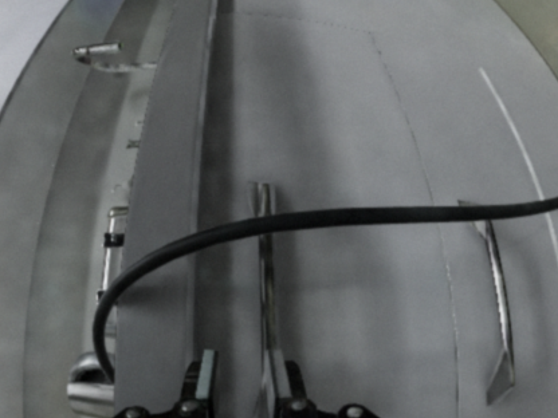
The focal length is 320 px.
For the log: distance between the spot at column 203, row 252 and the spot at column 436, row 306 in inches? Answer in JSON.
Answer: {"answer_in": 6.9}
Need the camera-distance difference: the spot at column 467, row 144 minus the spot at column 533, row 415. Measure in inches. Answer in JSON.
Answer: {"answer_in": 4.5}
From where this photo was taken, how far away is the spot at column 511, row 233 in inches? Answer in JSON.
Answer: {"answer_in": 10.5}
Which is more close to camera, the spot at column 8, row 105 or the spot at column 309, row 320? Answer in JSON.
Answer: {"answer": "spot at column 309, row 320"}
